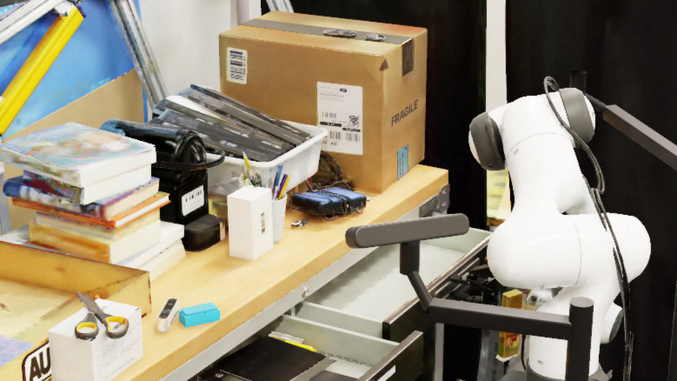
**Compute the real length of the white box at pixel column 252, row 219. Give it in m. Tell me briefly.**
Somewhere around 0.15 m.

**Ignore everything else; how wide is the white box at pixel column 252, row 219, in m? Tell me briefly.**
About 0.09 m, judging by the image.

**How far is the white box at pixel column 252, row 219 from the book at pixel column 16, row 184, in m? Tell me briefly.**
approx 0.43 m

